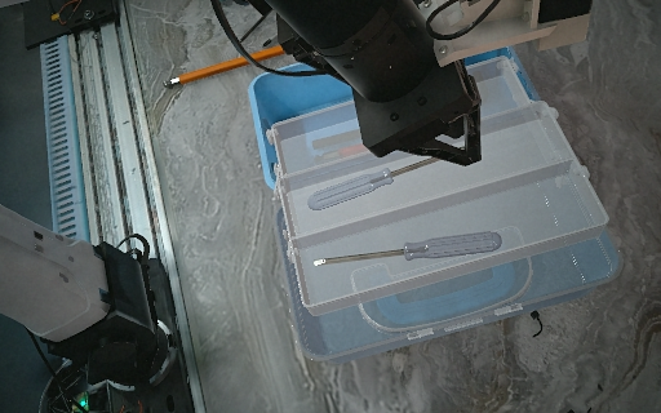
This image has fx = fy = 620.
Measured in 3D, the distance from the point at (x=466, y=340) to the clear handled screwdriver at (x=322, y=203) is 18 cm.
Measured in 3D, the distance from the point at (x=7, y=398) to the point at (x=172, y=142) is 32 cm.
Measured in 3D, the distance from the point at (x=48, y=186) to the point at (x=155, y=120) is 15 cm.
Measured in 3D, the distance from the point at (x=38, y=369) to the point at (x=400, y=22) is 50 cm.
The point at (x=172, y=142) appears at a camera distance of 73 cm.
